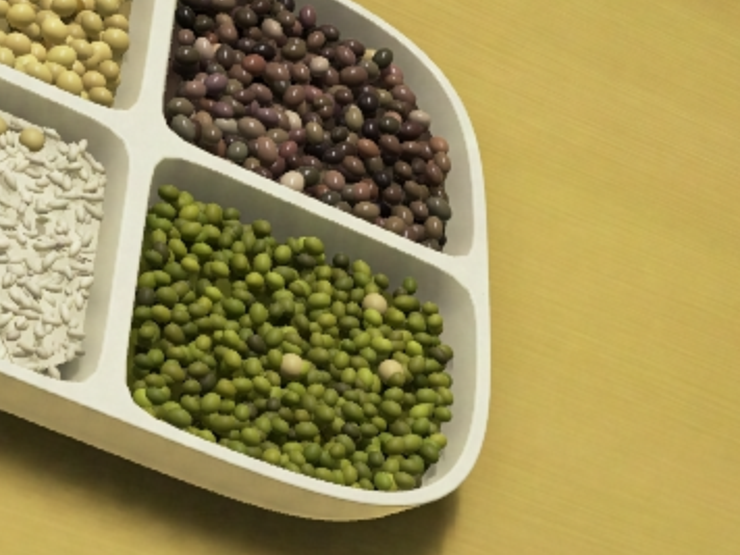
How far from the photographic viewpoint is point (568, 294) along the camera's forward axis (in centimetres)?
56.0

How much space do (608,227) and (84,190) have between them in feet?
0.532

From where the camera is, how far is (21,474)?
1.422 feet

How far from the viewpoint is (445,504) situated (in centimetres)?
48.7

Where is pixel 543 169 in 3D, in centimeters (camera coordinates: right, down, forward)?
(4.3, -2.7, 59.2)

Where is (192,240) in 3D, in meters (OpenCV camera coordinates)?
(-0.036, -0.008, 0.482)

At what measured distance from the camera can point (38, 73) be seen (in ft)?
1.608

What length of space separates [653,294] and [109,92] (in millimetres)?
153

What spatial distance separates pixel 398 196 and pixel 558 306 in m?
0.057

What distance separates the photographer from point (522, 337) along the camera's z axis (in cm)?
53.9

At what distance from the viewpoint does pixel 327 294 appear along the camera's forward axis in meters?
0.489

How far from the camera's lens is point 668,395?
55.2cm

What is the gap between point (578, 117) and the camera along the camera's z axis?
2.024 ft

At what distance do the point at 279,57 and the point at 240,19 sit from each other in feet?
0.040

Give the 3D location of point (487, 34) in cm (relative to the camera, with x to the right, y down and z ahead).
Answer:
(3.0, -6.3, 62.3)

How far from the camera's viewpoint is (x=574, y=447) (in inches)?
20.52
